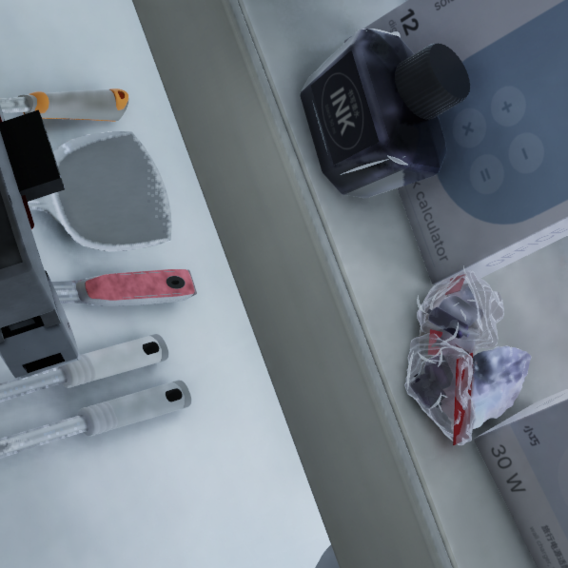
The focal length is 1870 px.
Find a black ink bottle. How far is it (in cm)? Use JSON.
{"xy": [340, 97], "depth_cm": 79.0}
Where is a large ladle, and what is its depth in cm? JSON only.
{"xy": [91, 100], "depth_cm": 135.6}
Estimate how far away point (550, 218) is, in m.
0.779
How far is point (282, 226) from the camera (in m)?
0.791
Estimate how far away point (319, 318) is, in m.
0.781
